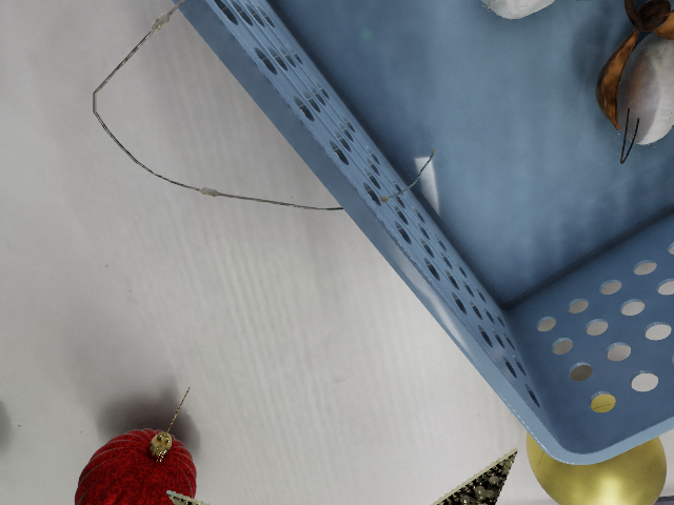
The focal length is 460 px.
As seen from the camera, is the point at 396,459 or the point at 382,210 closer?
the point at 382,210

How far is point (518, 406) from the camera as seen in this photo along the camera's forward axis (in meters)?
0.142

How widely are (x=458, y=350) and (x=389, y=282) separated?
53 mm

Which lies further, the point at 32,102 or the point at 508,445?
the point at 508,445

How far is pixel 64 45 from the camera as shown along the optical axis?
187mm

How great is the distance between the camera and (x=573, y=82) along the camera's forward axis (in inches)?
7.20

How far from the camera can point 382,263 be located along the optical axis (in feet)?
0.717

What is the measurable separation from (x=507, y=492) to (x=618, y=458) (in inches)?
3.87

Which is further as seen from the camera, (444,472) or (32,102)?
(444,472)

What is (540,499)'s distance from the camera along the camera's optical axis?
274 millimetres

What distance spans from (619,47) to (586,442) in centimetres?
13.3

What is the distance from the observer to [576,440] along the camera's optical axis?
0.152m

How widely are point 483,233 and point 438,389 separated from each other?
3.56 inches

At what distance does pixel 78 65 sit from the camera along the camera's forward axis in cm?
18.9

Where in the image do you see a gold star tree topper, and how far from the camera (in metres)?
(489, 485), 0.081 metres

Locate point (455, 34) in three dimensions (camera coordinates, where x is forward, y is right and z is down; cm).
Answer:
(17.8, 4.5, -8.4)

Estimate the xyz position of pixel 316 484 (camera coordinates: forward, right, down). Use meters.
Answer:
(0.276, -0.012, 0.138)

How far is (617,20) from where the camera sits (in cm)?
17.4
